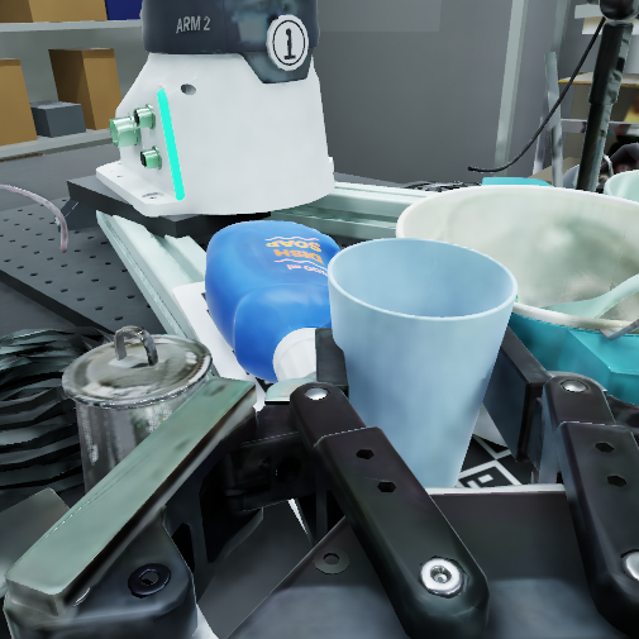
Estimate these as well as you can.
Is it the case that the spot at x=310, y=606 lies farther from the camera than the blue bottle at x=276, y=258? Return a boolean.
false
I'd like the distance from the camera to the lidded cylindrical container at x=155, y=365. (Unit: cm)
about 22.7 cm
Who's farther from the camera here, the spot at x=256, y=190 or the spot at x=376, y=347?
the spot at x=256, y=190
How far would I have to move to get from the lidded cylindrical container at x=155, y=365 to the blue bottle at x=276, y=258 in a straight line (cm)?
about 6.8 cm
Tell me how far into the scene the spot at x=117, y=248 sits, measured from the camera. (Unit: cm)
about 50.0 cm
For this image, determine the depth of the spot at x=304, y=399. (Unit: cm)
about 12.4 cm
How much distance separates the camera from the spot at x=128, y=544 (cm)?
about 8.6 cm
